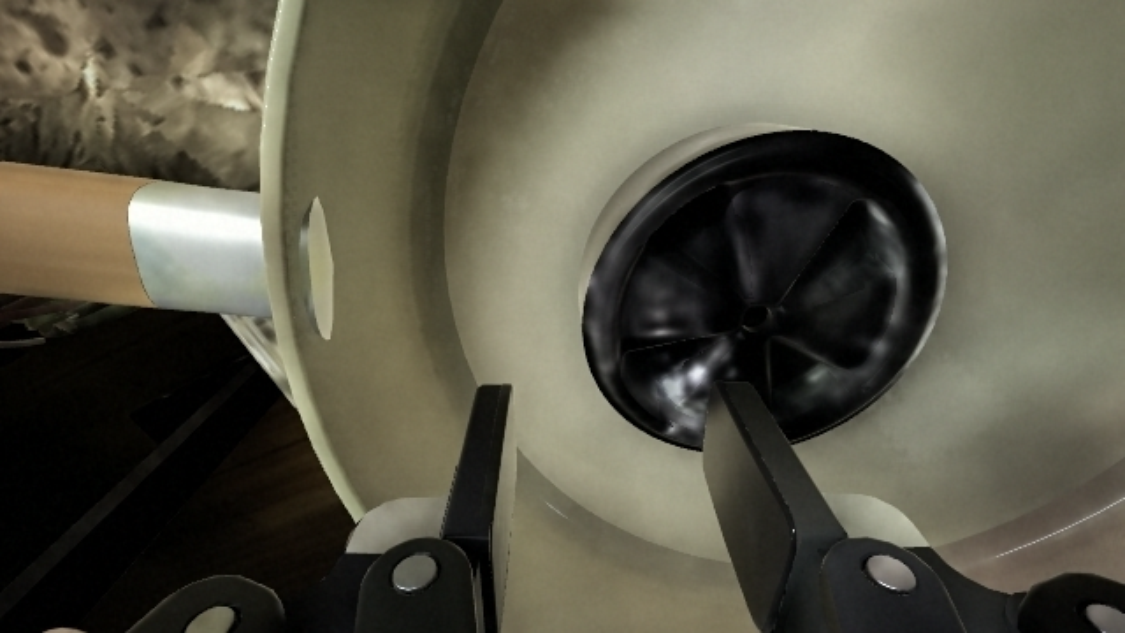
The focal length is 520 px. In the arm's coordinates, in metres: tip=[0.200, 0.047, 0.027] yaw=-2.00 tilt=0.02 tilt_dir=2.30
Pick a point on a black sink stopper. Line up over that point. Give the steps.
Black sink stopper: at (858, 287)
Where the gripper would land: (601, 348)
Offset right in the image ≈ 0.062 m
Offset up in the image ≈ 0.014 m
Image right, in the arm's axes = (cos(yaw), sin(yaw)) = (cos(-2.00), sin(-2.00)) = (-0.416, -0.909)
Image up, in the arm's axes = (-sin(yaw), cos(yaw)) = (0.909, -0.416)
Move = offset right × image right + offset up × image up = 0.062 × (-0.416, -0.909) + 0.014 × (0.909, -0.416) = (-0.013, -0.062) m
Target = tip + move = (0.200, 0.047) + (-0.013, -0.062) = (0.187, -0.015) m
Length of the move = √((-0.013)² + (-0.062)²) = 0.063 m
Lined up before moving (within 0.02 m)? 0.063 ≥ 0.02, so no
